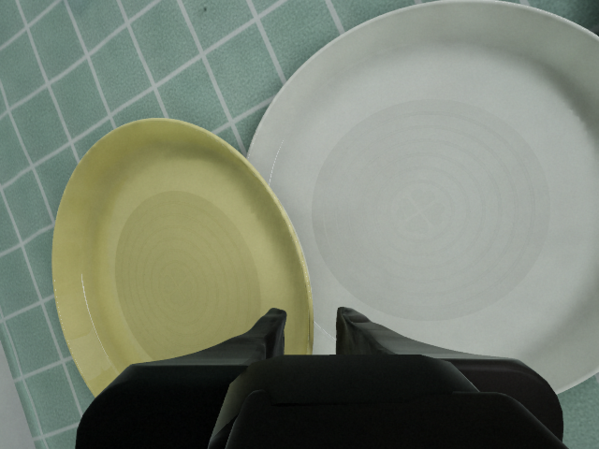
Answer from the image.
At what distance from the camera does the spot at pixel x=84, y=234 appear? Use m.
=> 0.194m
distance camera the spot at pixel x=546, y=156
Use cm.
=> 13.2cm
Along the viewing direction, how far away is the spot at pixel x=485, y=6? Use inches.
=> 4.8in
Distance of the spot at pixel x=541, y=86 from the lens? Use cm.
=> 13.2cm
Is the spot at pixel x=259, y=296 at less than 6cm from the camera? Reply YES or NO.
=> NO
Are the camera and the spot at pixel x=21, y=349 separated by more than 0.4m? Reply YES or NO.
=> NO
